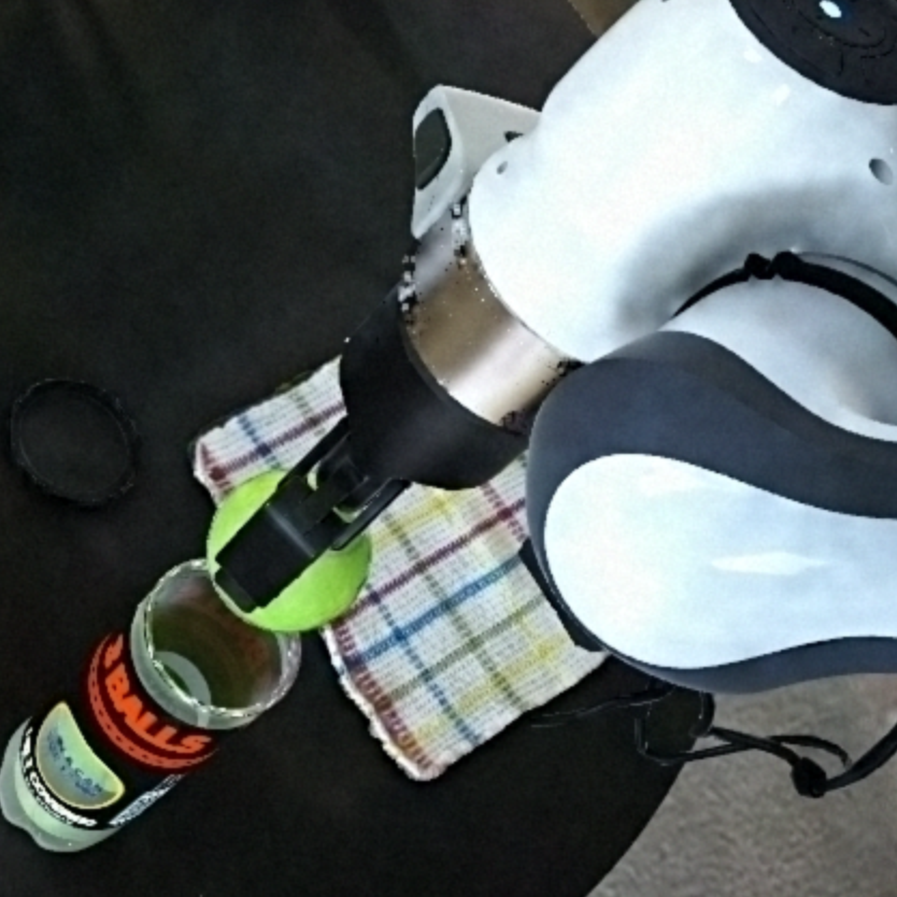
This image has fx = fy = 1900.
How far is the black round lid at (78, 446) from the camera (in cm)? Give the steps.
True span: about 8.2 cm
Endpoints: (23, 391), (124, 492)
Span in the image = sqrt((124 - 23)^2 + (492 - 391)^2) = 143 px
Depth = focal length * true span / span in the image = 1900 * 8.2 / 143 = 109.0 cm
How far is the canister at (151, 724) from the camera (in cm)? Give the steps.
True span: about 7.2 cm
Endpoints: (84, 661), (195, 766)
Span in the image = sqrt((195 - 84)^2 + (766 - 661)^2) = 153 px
Depth = focal length * true span / span in the image = 1900 * 7.2 / 153 = 89.4 cm
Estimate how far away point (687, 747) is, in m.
1.235
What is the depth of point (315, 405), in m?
1.206
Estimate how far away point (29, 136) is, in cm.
119.1
